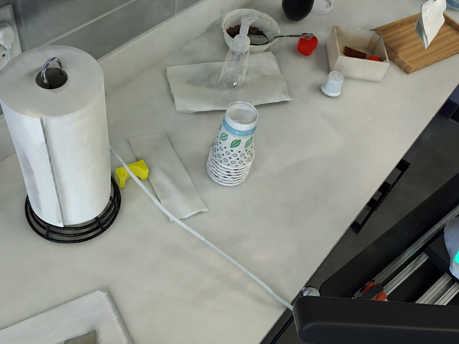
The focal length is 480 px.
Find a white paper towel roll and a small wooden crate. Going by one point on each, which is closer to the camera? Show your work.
White paper towel roll: pixel (65, 142), depth ~ 66.6 cm
Small wooden crate: pixel (340, 65), depth ~ 122.2 cm
Depths: 66.6 < 122.2
Answer: white paper towel roll
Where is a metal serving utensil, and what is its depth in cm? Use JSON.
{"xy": [256, 39], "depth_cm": 124.4}
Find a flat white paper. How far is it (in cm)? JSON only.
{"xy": [160, 175], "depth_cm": 97.1}
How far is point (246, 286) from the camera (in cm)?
85.2
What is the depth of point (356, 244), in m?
1.943
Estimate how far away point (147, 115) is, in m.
1.081
